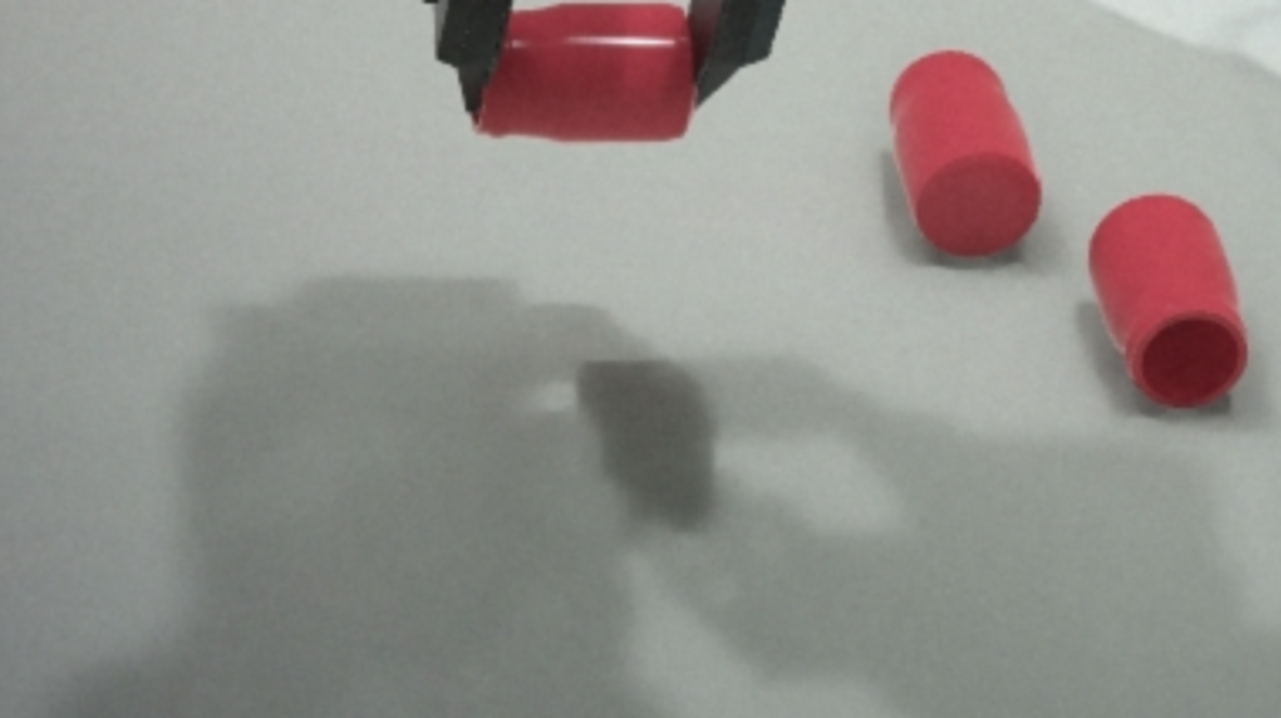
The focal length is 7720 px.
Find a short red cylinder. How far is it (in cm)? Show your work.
Pixel: (605, 58)
Edge pixels: (584, 3), (584, 144)
Span in pixels = 144 - 3 = 141 px
Physical span ≈ 2.7 cm
Distance from the camera = focal length * physical span / span in pixels = 7720 * 2.7 / 141 = 147.8 cm
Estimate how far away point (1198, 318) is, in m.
1.535
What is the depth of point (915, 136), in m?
1.587
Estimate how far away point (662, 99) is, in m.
1.502
